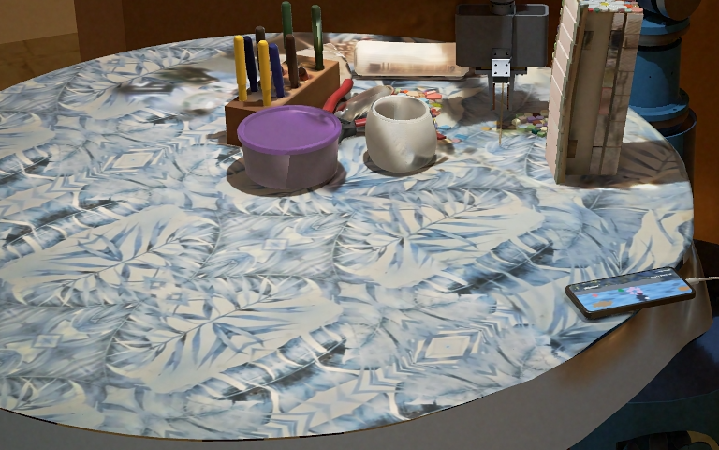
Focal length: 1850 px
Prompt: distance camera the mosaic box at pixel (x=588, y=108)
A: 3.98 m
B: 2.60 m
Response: B: 2.60 m

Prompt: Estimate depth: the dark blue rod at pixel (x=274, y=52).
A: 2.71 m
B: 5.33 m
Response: A: 2.71 m

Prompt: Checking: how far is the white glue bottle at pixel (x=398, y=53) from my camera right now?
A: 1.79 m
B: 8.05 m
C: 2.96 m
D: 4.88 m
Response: C: 2.96 m

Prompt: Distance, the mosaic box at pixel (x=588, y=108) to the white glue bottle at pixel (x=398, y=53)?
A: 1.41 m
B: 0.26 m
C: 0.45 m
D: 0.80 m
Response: C: 0.45 m

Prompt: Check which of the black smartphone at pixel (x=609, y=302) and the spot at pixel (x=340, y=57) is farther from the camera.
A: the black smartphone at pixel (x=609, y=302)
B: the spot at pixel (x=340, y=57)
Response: B: the spot at pixel (x=340, y=57)

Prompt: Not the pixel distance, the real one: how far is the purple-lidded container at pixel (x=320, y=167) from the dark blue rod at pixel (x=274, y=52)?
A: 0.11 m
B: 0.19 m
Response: B: 0.19 m

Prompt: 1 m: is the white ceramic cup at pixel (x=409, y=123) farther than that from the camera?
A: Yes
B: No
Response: A: Yes

